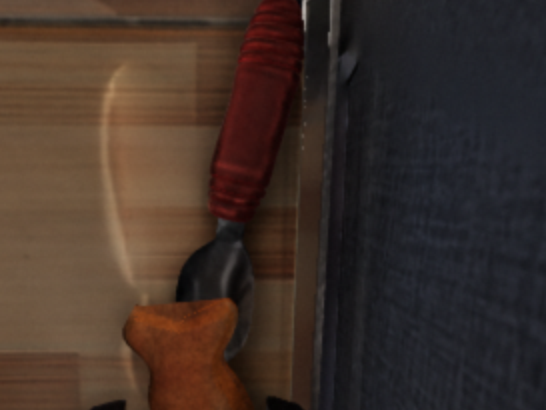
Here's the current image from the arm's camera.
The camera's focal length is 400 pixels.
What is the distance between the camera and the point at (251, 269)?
The depth is 158 mm.
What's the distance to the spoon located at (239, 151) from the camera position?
Around 144 mm.
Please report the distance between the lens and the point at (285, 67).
148 mm or so.
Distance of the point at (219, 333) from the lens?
141 mm.
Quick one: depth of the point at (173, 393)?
The depth is 142 mm.
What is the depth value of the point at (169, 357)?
Roughly 141 mm.
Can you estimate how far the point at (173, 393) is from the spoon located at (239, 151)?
Looks like 94 mm.
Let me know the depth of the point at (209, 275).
158 mm from the camera.
